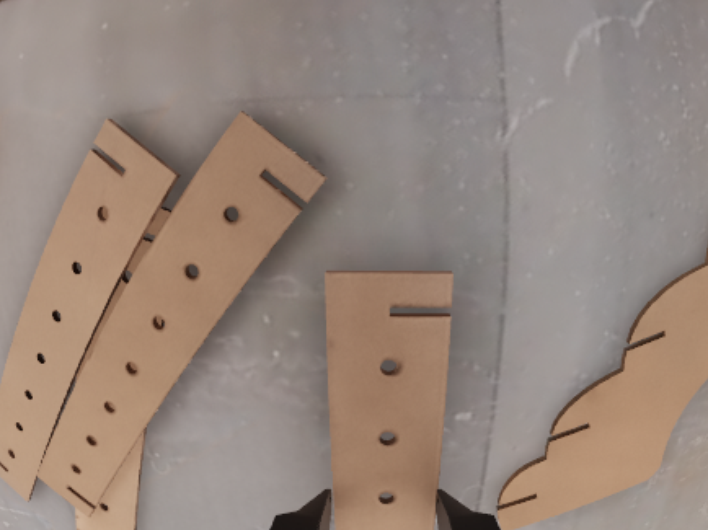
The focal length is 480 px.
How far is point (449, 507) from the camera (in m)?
0.12
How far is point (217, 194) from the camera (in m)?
0.14
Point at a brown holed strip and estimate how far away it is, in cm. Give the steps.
Position in the image: (371, 470)
Edges: (333, 471), (440, 471)
Span in the image = 440 - 333 = 107 px
Physical span ≈ 3.4 cm
Distance = focal length · physical span / span in the image = 480 · 3.4 / 107 = 15.3 cm
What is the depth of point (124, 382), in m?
0.16
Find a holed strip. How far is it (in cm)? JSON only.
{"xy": [82, 315], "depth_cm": 15.2}
